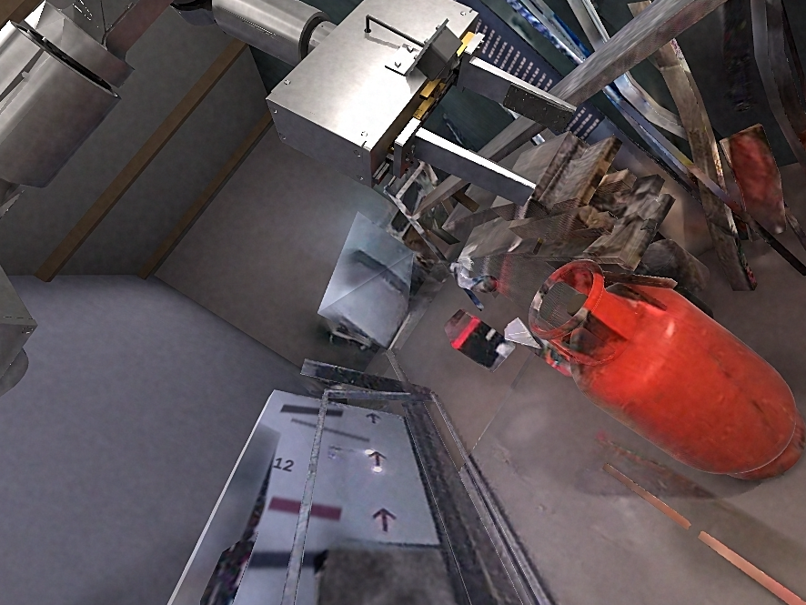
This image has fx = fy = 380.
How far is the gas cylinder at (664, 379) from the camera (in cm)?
80.2
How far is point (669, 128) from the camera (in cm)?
111.9
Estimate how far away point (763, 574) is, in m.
0.727
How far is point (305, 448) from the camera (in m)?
1.741
